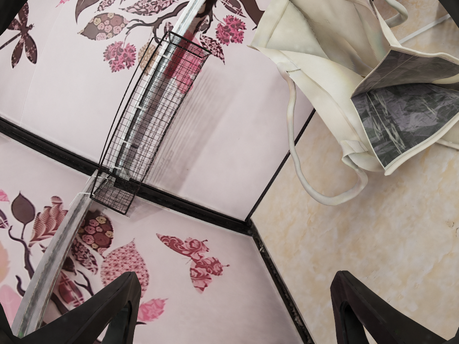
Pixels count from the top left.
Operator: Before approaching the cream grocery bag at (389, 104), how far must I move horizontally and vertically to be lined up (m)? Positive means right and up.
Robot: 0.154, 0.067
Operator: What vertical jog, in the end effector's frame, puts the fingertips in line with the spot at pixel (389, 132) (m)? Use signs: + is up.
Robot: 0.043
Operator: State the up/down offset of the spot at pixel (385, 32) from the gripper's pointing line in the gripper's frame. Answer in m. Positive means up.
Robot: 0.130
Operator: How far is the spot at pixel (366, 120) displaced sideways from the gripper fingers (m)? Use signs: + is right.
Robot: 0.118
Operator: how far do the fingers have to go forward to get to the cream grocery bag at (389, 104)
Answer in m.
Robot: 0.144
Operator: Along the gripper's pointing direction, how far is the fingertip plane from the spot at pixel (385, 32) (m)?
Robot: 0.107
